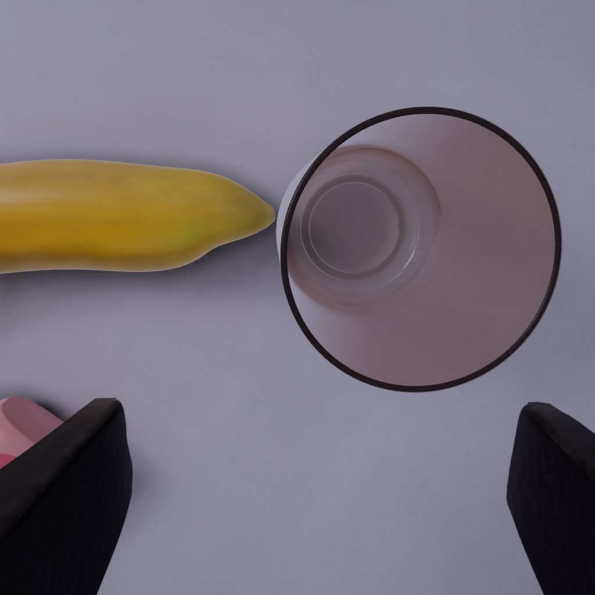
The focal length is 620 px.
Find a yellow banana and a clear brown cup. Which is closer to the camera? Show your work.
Yellow banana: at (72, 234), depth: about 20.0 cm
Clear brown cup: at (389, 251), depth: about 24.8 cm
Comparison: 20.0 < 24.8
Closer: yellow banana
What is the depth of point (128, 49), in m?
0.230
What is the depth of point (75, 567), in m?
0.097
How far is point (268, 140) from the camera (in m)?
0.240
